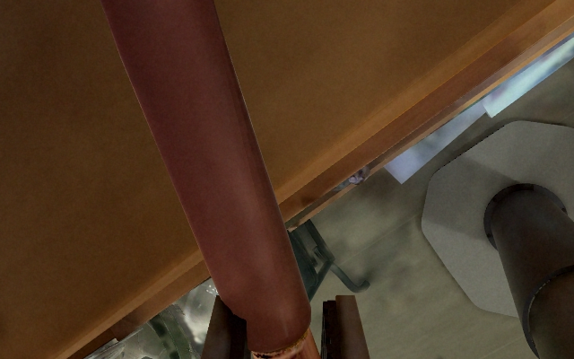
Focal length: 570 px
Between the spot at (171, 149) and the spot at (547, 192), how far is it, in mm? Answer in a sentence.
=> My estimate is 1564 mm.
camera to the spot at (233, 220) distance pls
Report lengths in mm. Tell me briefly.
=> 122 mm or so.
Tell me the depth offset from the spot at (571, 321) to the spot at (547, 192). Report lengths in mm. Tell me briefly.
=> Looks like 821 mm.
Can you tell how far the spot at (431, 196) is from the camera, in mm? Tell me briefly.
=> Depth: 1608 mm.
